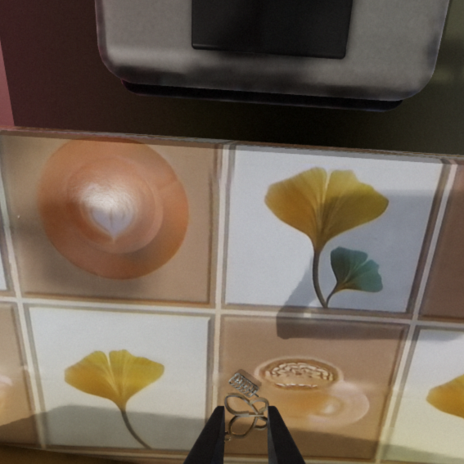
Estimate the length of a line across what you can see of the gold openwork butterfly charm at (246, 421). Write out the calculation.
True size ~ 1.6 cm
Edges: (246, 396), (247, 436)
Apparent size = sqrt((247 - 246)**2 + (436 - 396)**2) = 40 px
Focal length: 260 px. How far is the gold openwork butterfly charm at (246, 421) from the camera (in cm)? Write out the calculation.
Distance = focal length * true size / apparent size = 260 * 1.6 / 40 = 10.4 cm
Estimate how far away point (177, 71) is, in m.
0.35
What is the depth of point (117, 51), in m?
0.34
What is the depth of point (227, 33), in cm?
32.6
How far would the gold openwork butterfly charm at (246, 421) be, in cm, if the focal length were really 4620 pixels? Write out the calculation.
Distance = focal length * true size / apparent size = 4620 * 1.6 / 40 = 184.8 cm
